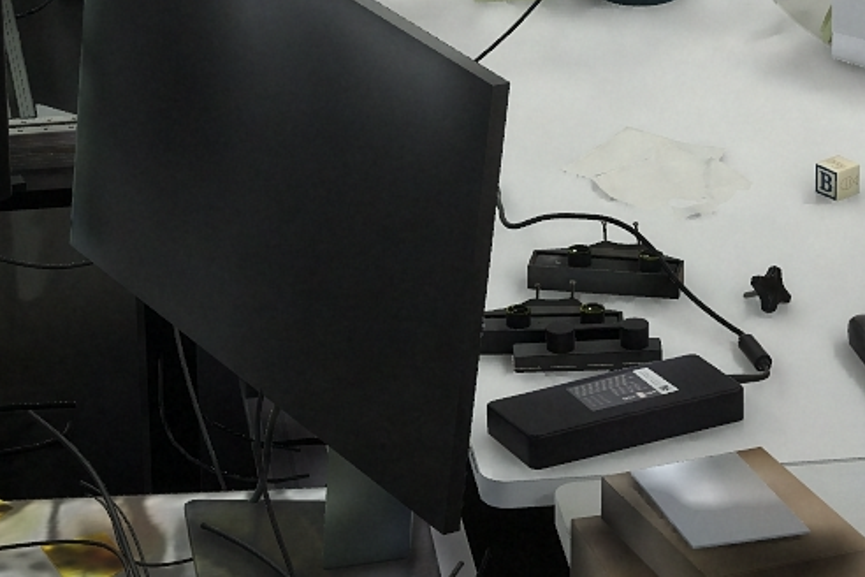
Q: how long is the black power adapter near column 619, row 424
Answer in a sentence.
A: The overall length of the black power adapter near column 619, row 424 works out to 0.7 feet.
